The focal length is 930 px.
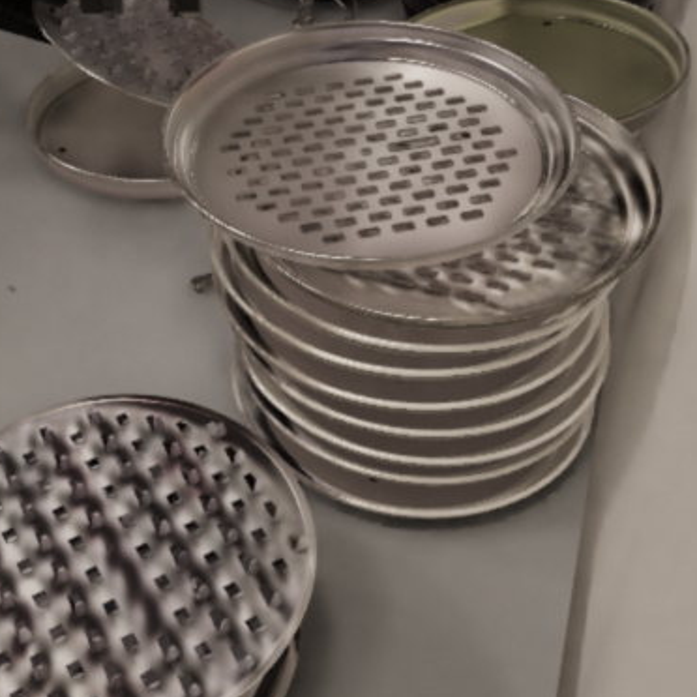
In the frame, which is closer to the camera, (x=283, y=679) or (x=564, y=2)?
(x=283, y=679)

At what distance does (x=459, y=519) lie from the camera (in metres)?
0.358

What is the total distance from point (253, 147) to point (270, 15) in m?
0.316

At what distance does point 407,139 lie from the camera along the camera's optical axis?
364 millimetres

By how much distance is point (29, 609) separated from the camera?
244mm

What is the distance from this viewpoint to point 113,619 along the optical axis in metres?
0.244

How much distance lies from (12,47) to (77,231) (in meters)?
0.196

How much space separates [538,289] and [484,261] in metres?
0.022

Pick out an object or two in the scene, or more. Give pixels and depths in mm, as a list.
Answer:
- round slotted metal plate (336, 57): 403 mm
- toothed disc (139, 598): 250 mm

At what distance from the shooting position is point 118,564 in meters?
0.257

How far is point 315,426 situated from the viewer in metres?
0.349

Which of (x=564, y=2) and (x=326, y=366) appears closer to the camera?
(x=326, y=366)

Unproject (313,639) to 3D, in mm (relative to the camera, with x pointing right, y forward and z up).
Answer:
(-12, 317, -102)

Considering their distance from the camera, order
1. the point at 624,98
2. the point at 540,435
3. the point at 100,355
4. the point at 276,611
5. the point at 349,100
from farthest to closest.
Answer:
the point at 624,98, the point at 100,355, the point at 349,100, the point at 540,435, the point at 276,611

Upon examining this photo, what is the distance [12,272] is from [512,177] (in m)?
0.242

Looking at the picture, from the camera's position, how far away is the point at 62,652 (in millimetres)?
236

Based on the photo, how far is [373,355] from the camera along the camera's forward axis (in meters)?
0.334

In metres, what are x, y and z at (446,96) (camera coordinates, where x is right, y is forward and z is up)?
(0.038, 0.385, 0.099)
